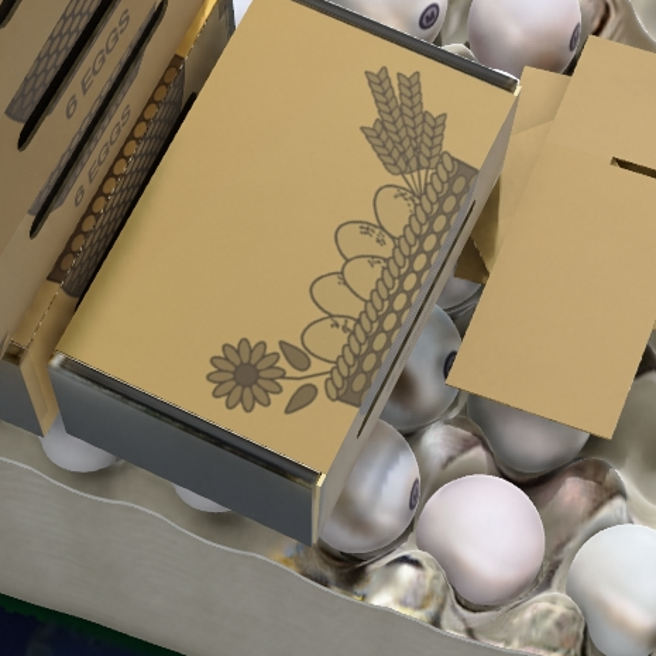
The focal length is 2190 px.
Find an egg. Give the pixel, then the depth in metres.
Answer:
[625, 605], 0.696 metres

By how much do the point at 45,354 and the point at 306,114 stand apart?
0.365 feet

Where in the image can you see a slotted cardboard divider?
[580,217]

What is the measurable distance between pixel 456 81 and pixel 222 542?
172mm

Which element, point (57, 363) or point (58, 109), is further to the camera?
point (57, 363)

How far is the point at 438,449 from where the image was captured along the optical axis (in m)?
0.725

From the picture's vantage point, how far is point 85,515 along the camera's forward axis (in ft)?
2.593

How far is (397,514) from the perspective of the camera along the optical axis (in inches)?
28.40

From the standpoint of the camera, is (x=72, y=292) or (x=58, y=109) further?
(x=72, y=292)

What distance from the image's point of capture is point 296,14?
70.4cm

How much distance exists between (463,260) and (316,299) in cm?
9.2

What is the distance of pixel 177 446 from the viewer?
0.670 metres

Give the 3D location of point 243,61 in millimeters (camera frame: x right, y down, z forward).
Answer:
(-27, -85, 697)

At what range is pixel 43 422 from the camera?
2.322 ft

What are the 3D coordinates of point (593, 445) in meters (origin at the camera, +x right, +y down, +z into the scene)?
(0.091, 0.040, 0.753)

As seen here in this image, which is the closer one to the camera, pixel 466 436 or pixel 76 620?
pixel 466 436

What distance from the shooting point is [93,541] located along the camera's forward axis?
0.819m

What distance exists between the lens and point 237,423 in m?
0.651

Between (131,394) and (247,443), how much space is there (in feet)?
0.125
